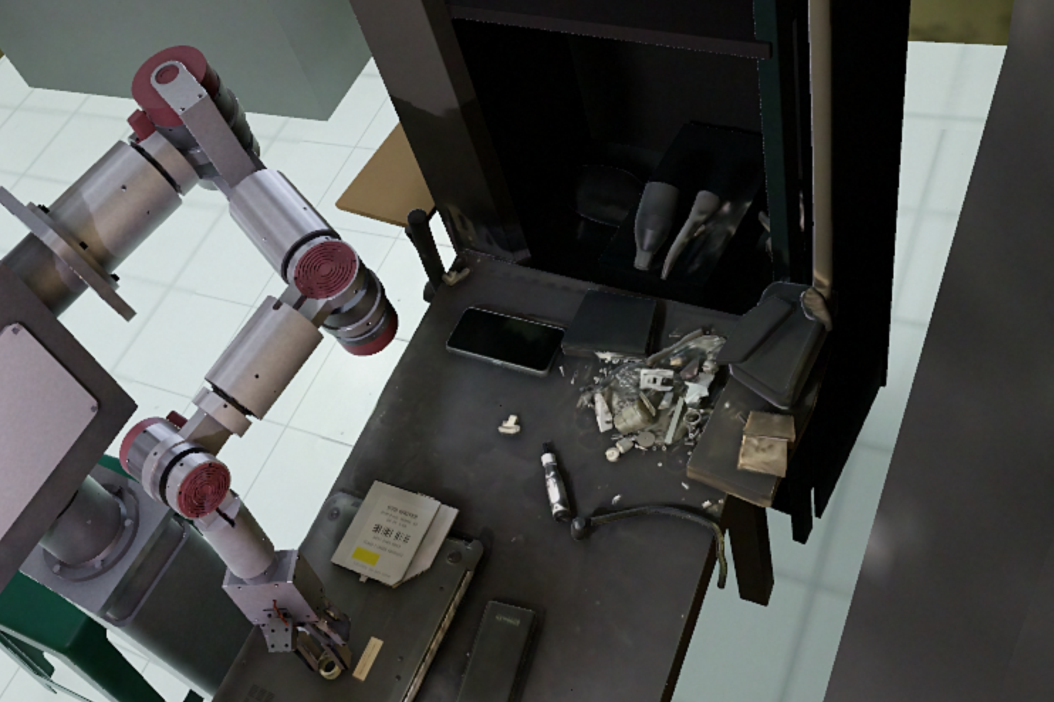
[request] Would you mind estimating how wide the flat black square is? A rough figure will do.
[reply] About 0.1 m across.
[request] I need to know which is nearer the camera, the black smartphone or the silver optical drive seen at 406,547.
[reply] The silver optical drive, by the look of it.
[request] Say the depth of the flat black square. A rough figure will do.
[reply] The depth is 1.4 m.
